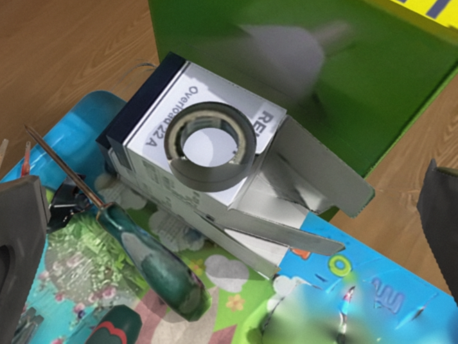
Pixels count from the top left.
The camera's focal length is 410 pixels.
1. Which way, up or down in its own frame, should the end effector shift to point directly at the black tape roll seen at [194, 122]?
down
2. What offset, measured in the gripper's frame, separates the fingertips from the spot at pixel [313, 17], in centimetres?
5.5 to the right; 1.3 up; 17.0 forward
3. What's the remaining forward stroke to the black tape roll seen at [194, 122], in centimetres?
14.8
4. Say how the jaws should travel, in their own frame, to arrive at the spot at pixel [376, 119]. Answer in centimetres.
10.5 to the right; 5.3 down; 17.3 forward
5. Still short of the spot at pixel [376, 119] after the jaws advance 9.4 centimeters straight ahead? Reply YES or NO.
YES
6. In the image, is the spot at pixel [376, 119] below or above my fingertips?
above
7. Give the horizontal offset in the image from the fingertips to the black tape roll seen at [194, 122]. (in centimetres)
1.6 to the left
